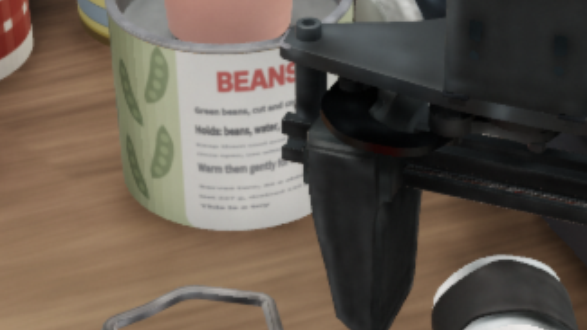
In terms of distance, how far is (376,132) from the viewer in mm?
292

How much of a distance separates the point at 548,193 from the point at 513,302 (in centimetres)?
3.4

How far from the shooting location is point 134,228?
406mm

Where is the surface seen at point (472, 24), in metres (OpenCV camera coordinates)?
(0.032, -0.025, 0.275)

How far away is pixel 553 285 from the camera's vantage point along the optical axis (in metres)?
0.34

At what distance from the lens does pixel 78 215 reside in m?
0.41

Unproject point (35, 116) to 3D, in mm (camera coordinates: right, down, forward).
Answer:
(-76, -14, 454)

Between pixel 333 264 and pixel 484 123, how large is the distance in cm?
4.7

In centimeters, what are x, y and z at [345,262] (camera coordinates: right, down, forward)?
(1.1, 2.0, 31.4)

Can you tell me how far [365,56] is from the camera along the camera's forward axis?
0.975ft

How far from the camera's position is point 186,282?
0.39 metres

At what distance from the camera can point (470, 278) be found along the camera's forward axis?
33.5 centimetres

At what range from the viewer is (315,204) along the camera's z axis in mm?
308

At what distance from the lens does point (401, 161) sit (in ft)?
1.00
